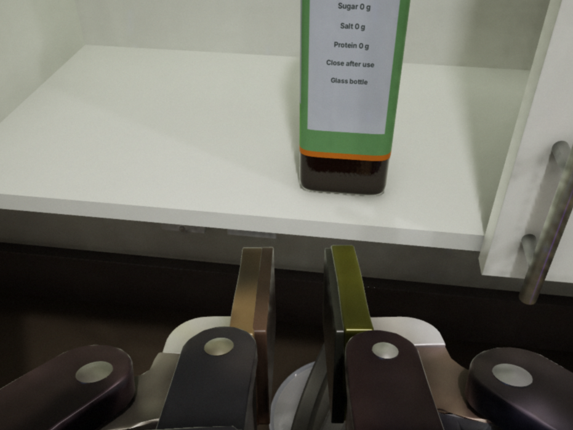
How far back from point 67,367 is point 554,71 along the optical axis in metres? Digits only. 0.231
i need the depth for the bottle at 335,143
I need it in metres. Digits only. 0.431
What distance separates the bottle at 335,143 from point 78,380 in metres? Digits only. 0.362
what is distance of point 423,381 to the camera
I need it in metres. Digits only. 0.084
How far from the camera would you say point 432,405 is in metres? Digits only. 0.079
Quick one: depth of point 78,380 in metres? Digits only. 0.084
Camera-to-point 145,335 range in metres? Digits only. 0.945
